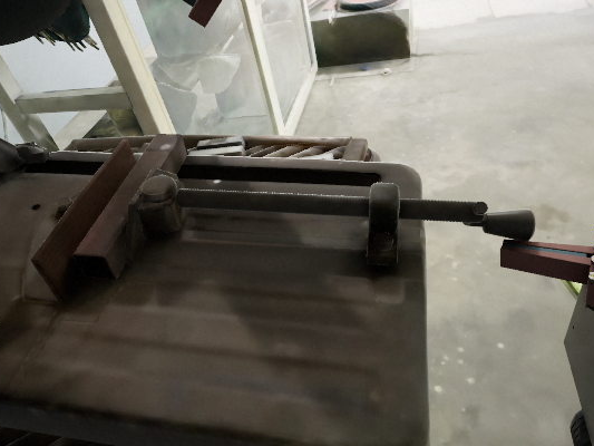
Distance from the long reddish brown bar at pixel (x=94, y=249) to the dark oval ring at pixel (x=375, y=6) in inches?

70.4

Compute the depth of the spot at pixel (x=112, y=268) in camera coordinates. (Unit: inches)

14.3

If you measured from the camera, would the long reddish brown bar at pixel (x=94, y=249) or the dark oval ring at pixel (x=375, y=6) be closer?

long reddish brown bar

